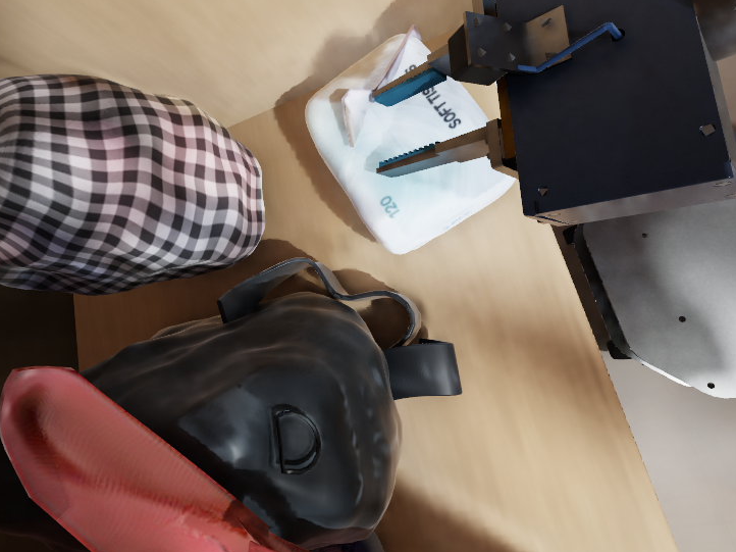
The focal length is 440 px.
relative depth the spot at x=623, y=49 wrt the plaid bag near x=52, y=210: -44 mm
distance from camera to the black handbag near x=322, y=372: 225 mm
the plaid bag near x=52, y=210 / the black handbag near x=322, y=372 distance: 180 mm
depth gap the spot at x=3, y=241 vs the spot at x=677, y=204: 32 mm
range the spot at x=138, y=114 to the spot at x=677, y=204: 299 mm
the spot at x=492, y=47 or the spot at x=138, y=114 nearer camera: the spot at x=492, y=47
